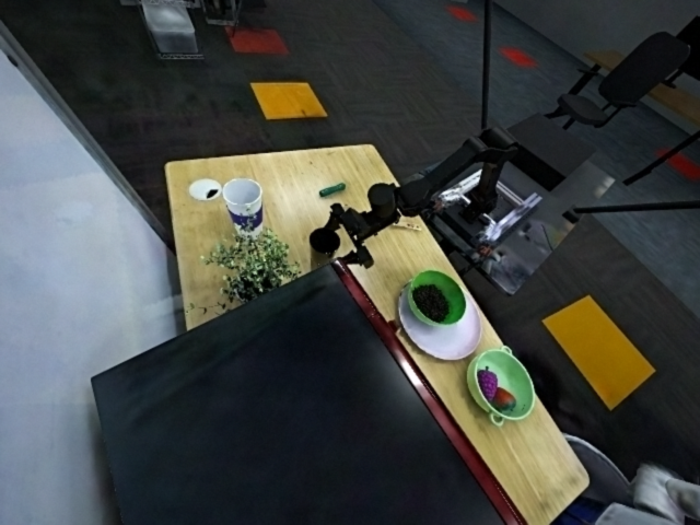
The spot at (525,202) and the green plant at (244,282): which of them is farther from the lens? The spot at (525,202), it's more distant.
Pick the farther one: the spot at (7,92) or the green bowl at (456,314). The green bowl at (456,314), I'd say.
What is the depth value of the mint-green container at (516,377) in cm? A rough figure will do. About 66 centimeters.
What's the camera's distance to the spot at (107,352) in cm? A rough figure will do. Approximately 38 centimeters.
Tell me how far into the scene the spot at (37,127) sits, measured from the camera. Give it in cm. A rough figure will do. Close to 38 centimeters.
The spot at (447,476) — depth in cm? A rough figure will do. Close to 30 centimeters.
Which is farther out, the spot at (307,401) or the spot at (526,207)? My answer is the spot at (526,207).
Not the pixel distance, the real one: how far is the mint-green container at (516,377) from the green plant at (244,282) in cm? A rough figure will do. roughly 72 centimeters
